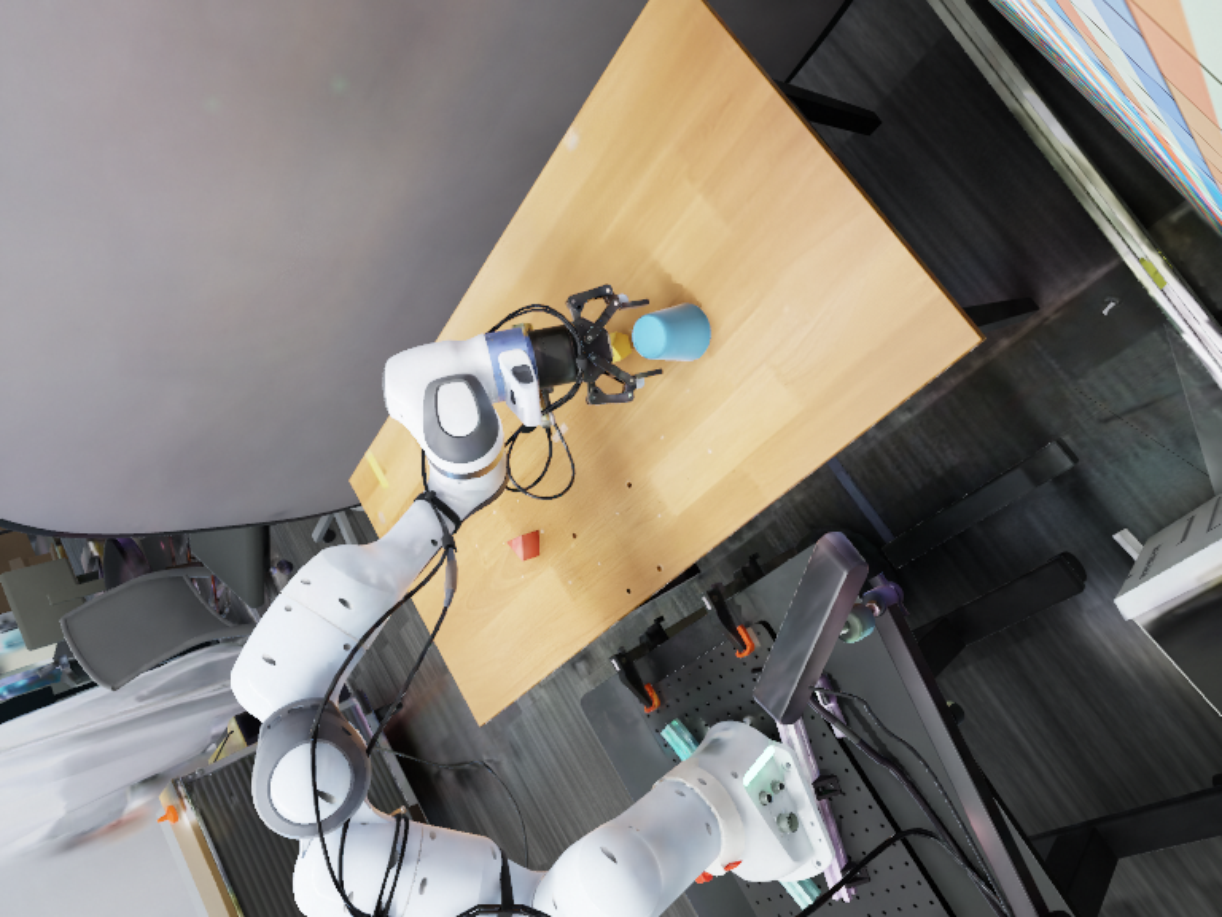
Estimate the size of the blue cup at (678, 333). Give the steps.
Physical span: about 10.4 cm
Edge pixels: (635, 346), (709, 325)
Span in the image = sqrt((709 - 635)^2 + (346 - 325)^2) = 77 px
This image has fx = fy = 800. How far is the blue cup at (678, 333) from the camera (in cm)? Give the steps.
Distance = focal length * physical span / span in the image = 800 * 10.4 / 77 = 108.1 cm
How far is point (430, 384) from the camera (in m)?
0.94
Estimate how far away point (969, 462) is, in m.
1.58
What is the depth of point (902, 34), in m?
1.51
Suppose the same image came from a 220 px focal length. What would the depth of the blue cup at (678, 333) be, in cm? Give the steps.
Distance = focal length * physical span / span in the image = 220 * 10.4 / 77 = 29.7 cm
